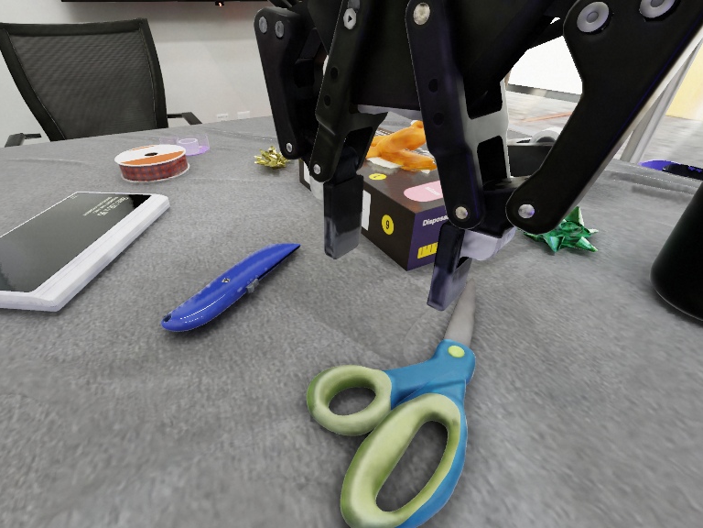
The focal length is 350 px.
Q: How far into the scene is the chair at (63, 90), counting from the camera (cm)?
A: 107.3cm.
Q: Need depth of the blue utility knife at (223, 295) from the camera. Answer in cm.
A: 25.3cm.
Q: please estimate depth for the spot at pixel (46, 20)
Answer in cm.
A: 131.4cm.
Q: Tell me if the round spool at (146, 165) is farther away than the spot at pixel (590, 411).
A: Yes.
Q: What is the depth value of the spot at pixel (465, 465) (cm)?
A: 17.9cm.
Q: How far is the spot at pixel (271, 454) from me, looking through this camera (cm)?
A: 17.5cm.
